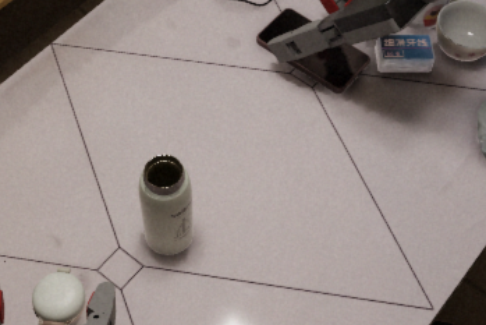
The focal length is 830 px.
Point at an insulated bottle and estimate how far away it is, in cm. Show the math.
Location: (171, 190)
Edges: (140, 206), (191, 203)
Apparent size = √((191 − 140)² + (206 − 203)²) = 51 px
Real size ≈ 6.3 cm
Depth = focal length × real size ÷ apparent size = 830 × 6.3 ÷ 51 = 102.5 cm
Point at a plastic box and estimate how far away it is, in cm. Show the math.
Location: (401, 50)
Edges: (375, 53), (434, 53)
Apparent size = 434 − 375 = 59 px
Real size ≈ 8.8 cm
Depth = focal length × real size ÷ apparent size = 830 × 8.8 ÷ 59 = 123.8 cm
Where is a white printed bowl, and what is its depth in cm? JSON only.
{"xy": [465, 28], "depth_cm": 131.7}
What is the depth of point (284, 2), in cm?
136.0
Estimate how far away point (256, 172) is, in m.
1.18
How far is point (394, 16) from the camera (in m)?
1.01
